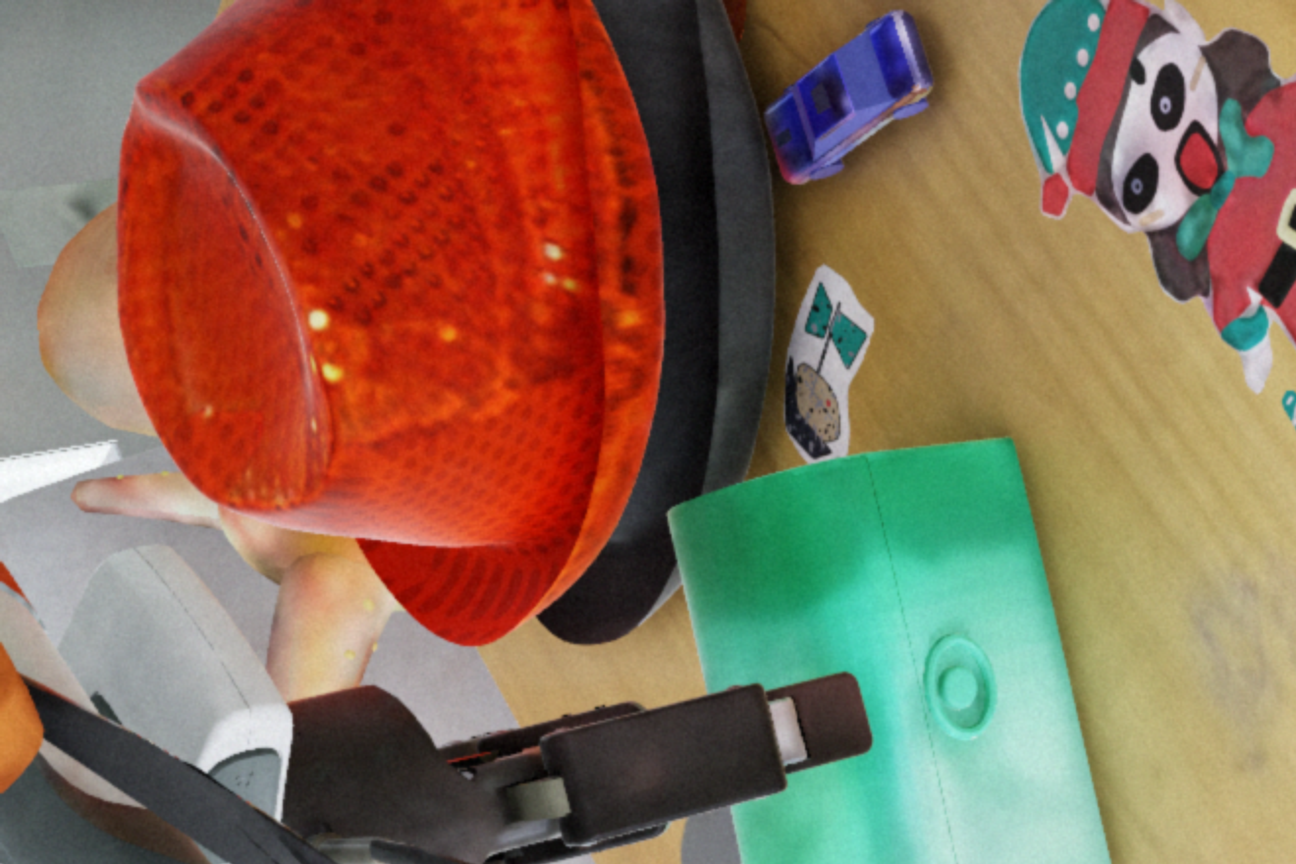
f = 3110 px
| distance from camera to the green box (centimeters) | 85 |
